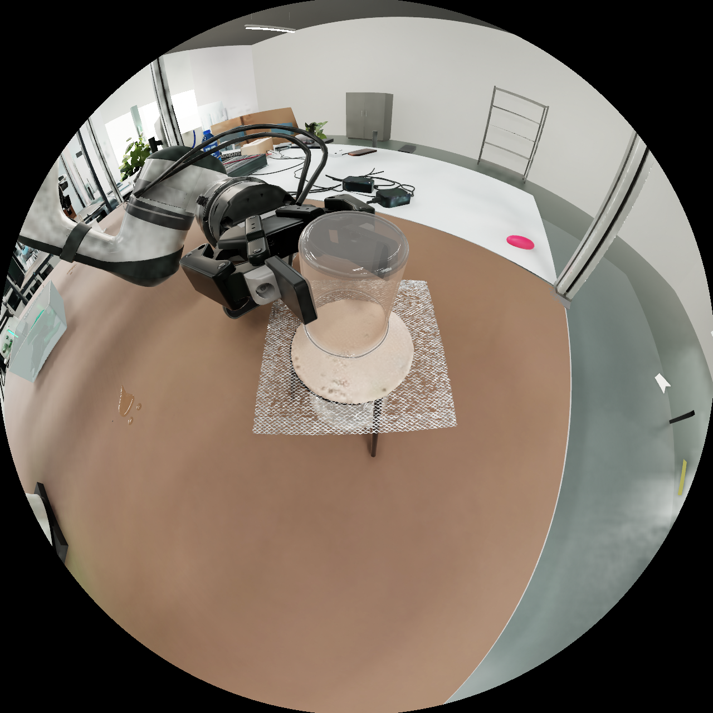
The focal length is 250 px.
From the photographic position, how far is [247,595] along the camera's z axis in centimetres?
15.6

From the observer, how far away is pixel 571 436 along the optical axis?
36.06 inches

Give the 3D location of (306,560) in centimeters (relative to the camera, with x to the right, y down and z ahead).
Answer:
(-5.0, 20.5, 18.6)

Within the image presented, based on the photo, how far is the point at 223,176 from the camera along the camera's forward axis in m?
0.209

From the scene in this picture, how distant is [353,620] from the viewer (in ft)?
0.486

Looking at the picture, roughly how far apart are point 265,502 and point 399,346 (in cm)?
20.8

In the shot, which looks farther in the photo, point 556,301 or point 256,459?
point 556,301

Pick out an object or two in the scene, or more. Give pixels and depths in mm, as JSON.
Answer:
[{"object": "wire gauze square", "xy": [367, 384], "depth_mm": 149}, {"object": "clear beaker", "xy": [345, 285], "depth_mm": 83}]

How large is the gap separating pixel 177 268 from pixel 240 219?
6.80 inches

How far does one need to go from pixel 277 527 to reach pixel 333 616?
11.9 centimetres

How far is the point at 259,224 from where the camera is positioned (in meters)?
0.129

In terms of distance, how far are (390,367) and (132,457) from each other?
14.29 inches

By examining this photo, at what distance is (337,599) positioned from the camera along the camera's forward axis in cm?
16.3

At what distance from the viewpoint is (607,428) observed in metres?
0.910

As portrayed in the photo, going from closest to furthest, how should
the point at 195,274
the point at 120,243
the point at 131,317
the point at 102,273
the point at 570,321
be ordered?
1. the point at 195,274
2. the point at 120,243
3. the point at 131,317
4. the point at 102,273
5. the point at 570,321

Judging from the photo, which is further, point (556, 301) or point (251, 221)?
point (556, 301)

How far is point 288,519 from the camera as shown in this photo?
20.8 cm

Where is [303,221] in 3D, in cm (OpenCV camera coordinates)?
(-3.5, -9.1, 14.7)
